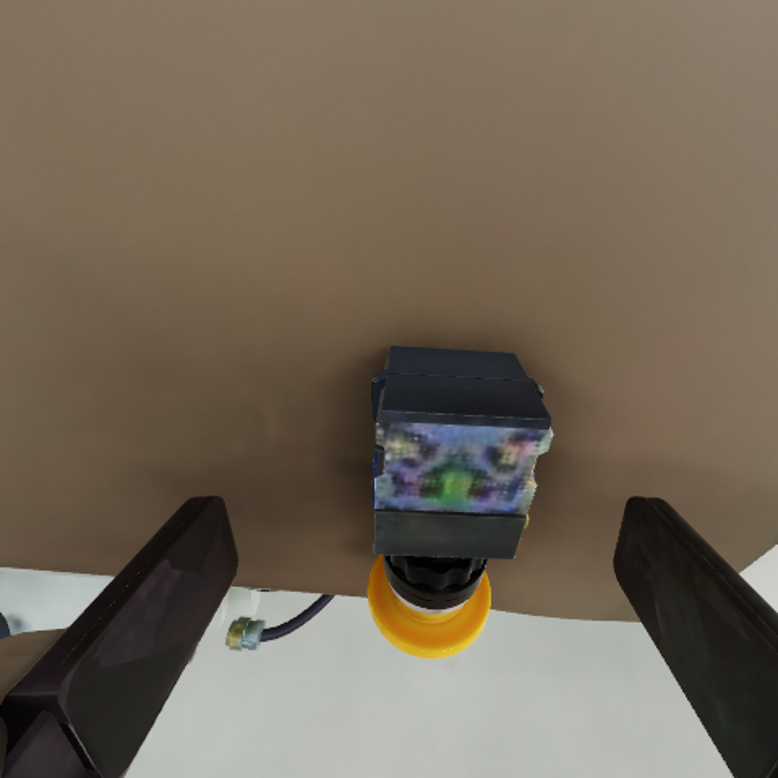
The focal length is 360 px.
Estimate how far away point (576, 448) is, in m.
0.106
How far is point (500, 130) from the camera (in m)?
0.063
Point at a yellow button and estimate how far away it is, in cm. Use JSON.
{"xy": [428, 595], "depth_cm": 8.9}
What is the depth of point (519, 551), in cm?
13.6
